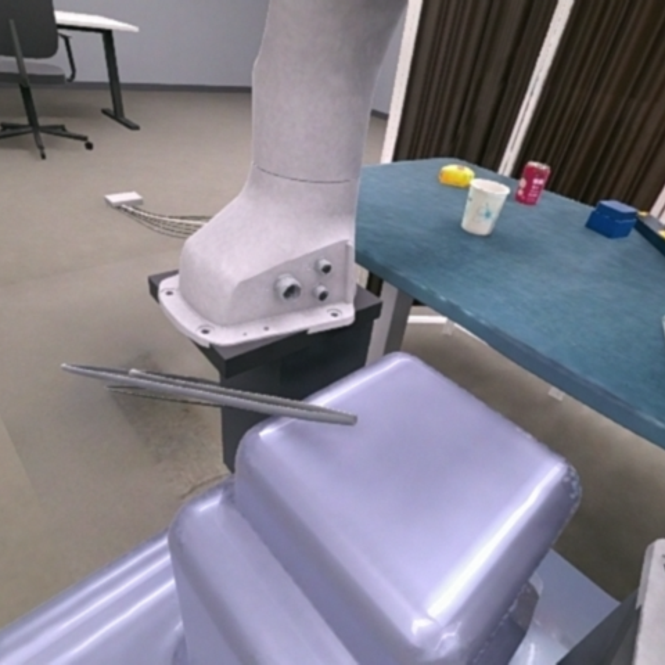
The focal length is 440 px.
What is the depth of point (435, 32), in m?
1.22
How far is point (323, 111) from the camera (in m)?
0.37
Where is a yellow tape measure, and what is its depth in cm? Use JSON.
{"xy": [446, 173], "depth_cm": 102.2}
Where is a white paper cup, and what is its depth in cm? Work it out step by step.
Pixel: (482, 209)
Edge pixels: (480, 233), (490, 181)
Size in the image = sqrt((490 - 480)^2 + (233 - 181)^2) = 53 px
Actual size ≈ 10.1 cm
Depth = focal length * actual size / size in the image = 440 * 10.1 / 53 = 83.8 cm
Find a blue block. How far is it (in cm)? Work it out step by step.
Pixel: (600, 219)
Edge pixels: (596, 210), (631, 228)
Size in the image = sqrt((631 - 596)^2 + (228 - 210)^2) = 39 px
Actual size ≈ 8.0 cm
Depth = focal length * actual size / size in the image = 440 * 8.0 / 39 = 90.3 cm
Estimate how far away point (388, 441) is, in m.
0.33
